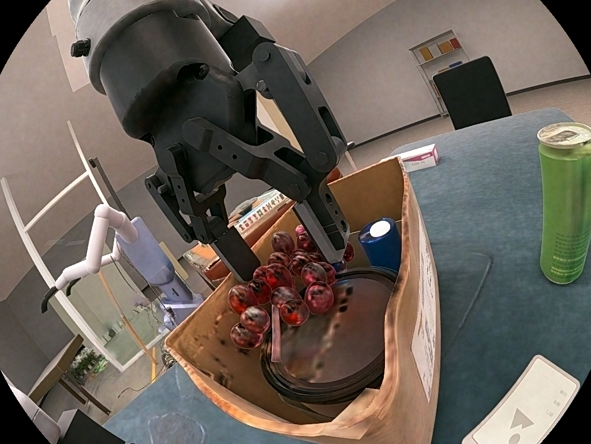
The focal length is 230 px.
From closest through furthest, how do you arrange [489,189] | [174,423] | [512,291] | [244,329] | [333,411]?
[333,411] → [244,329] → [512,291] → [174,423] → [489,189]

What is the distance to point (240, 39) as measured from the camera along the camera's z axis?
0.124m

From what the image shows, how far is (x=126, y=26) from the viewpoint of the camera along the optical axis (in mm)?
61

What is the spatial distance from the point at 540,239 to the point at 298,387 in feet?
1.016

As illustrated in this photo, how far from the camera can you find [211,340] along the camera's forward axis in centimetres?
14.3

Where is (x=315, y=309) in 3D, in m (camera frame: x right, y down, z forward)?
(0.012, 0.051, 0.125)

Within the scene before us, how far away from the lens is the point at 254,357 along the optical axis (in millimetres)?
153

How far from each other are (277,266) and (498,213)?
1.103 feet

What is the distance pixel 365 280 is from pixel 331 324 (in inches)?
1.37

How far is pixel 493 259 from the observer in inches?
7.78

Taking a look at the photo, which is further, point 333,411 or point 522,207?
point 522,207

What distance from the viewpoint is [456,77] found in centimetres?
94.0

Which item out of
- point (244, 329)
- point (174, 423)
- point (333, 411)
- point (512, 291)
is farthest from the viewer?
point (174, 423)

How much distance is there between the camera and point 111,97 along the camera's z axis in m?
0.080

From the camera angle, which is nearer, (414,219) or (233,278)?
(414,219)

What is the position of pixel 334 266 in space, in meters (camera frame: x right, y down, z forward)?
(0.029, 0.033, 0.165)

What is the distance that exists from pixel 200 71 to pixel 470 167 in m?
0.543

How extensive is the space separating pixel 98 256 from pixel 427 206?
1.193 m

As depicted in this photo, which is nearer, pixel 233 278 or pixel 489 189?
pixel 233 278

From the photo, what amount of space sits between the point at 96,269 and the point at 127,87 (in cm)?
106.3

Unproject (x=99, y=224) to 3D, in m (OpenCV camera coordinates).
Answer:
(-0.877, 0.009, 0.753)

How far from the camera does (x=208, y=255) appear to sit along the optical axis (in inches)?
44.54

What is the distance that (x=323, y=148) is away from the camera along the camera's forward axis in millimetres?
84
